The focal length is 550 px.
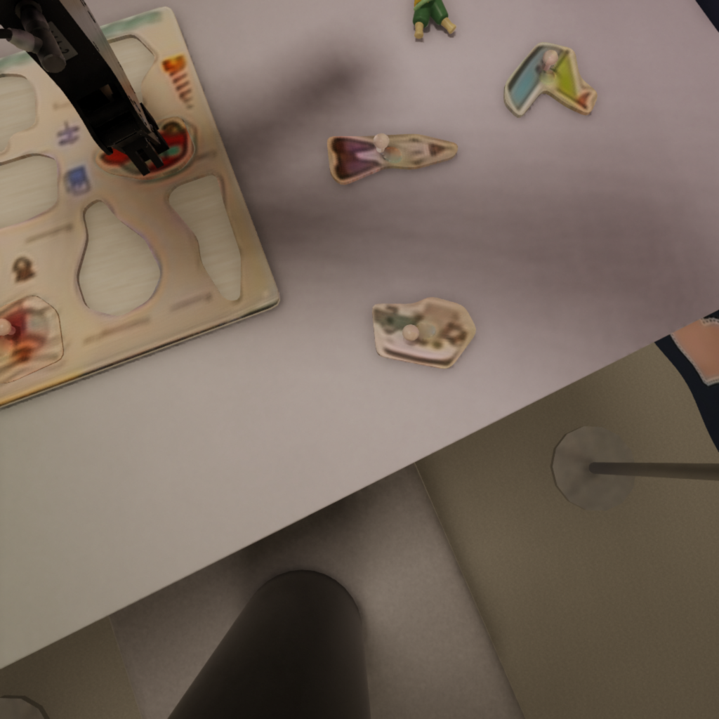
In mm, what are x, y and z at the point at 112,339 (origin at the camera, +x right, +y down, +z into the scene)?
(-146, -12, 327)

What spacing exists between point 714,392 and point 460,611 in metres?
0.437

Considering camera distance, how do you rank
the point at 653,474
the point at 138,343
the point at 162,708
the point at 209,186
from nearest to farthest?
the point at 138,343, the point at 209,186, the point at 162,708, the point at 653,474

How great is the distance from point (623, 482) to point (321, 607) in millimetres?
698

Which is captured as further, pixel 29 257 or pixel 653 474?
pixel 653 474

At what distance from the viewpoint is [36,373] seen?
322 mm

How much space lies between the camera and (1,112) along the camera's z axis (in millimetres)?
355

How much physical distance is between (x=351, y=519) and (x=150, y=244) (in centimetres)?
54.9

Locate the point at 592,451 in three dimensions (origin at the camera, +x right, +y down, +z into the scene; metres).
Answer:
(0.443, 0.174, 1.052)

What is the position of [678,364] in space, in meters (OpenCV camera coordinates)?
(0.337, 0.005, 0.585)

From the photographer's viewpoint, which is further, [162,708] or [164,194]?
[162,708]

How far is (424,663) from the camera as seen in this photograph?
753mm

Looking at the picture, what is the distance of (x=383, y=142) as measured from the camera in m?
0.344

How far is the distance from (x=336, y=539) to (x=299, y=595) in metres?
0.157

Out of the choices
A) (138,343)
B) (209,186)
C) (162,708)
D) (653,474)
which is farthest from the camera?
(653,474)

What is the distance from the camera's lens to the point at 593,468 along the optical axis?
102.6cm

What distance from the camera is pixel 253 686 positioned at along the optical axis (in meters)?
0.375

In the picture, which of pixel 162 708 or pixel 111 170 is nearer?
pixel 111 170

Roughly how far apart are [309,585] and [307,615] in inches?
4.98

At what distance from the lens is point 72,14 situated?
23.6cm

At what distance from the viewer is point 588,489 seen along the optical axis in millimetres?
1039

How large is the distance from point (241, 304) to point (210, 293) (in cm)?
2.0

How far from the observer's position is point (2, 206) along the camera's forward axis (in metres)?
0.343
